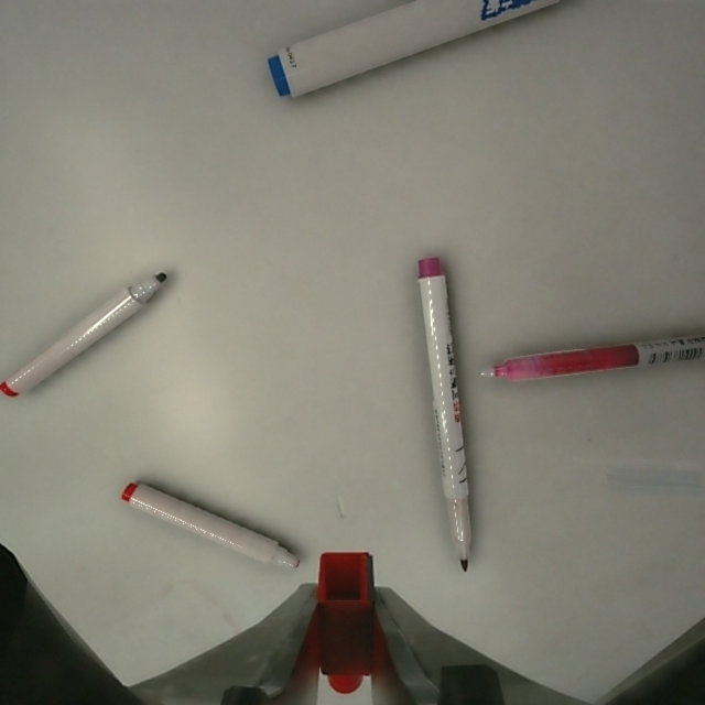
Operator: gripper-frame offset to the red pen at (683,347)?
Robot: right by 0.135m, up by 0.028m and forward by 0.087m
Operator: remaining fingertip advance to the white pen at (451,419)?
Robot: 0.081m
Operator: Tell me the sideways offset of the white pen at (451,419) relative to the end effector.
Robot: right by 0.042m
